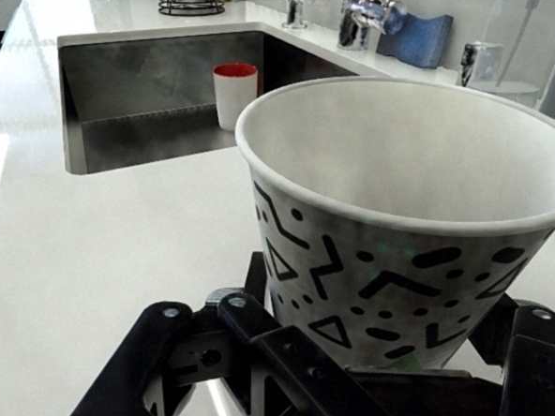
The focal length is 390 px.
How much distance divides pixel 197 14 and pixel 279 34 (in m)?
0.233

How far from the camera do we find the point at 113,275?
211mm

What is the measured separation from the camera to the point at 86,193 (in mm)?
277

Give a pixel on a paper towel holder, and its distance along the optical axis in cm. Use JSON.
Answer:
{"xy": [187, 3], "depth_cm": 87.6}

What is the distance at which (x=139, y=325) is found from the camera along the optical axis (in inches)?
3.93

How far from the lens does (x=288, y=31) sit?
0.768 m

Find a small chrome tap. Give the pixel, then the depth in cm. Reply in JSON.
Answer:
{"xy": [292, 14], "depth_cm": 78.7}

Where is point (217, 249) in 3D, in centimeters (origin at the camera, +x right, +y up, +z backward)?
(-3.6, -2.5, -23.0)

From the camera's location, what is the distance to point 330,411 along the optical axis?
70mm

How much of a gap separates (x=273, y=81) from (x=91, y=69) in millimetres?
379

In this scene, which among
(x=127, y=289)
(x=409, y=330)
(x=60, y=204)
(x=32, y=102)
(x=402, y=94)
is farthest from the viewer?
(x=32, y=102)

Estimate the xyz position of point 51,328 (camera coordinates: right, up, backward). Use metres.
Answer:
(-0.108, -0.057, -0.182)

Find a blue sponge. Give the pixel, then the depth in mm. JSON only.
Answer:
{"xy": [414, 43], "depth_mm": 566}

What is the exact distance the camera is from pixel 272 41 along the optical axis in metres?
0.836

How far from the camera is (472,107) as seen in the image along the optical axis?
0.429ft

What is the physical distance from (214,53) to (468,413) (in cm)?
87.0

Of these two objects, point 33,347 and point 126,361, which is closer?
point 126,361

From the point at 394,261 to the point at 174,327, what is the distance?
0.058 m

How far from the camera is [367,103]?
14.4 cm

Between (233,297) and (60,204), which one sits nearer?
(233,297)
